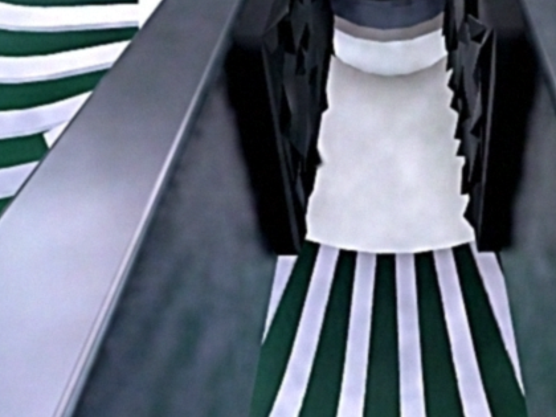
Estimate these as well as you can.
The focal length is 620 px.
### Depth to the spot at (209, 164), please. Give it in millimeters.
38 mm

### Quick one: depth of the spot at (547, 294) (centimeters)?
3.6 cm

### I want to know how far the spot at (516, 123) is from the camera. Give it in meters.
0.042 m

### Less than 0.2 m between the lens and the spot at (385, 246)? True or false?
true

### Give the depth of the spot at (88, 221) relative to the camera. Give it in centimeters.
3.0 cm

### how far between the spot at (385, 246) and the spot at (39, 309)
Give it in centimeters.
7.8 cm

